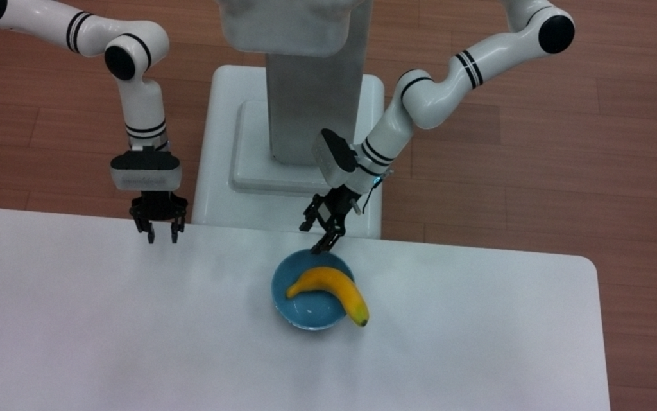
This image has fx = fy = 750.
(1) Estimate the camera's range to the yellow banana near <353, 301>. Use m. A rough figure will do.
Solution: Around 1.2 m.
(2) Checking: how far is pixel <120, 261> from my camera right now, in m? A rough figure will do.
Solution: Around 1.4 m.
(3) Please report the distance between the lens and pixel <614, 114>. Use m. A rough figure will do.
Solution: Around 2.5 m.
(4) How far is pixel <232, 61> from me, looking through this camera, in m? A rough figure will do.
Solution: Around 2.5 m.
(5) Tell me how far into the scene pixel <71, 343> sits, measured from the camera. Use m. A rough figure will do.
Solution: Around 1.3 m.
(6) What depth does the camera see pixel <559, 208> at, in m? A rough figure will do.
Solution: Around 2.3 m.
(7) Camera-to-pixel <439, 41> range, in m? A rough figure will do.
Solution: Around 2.6 m.
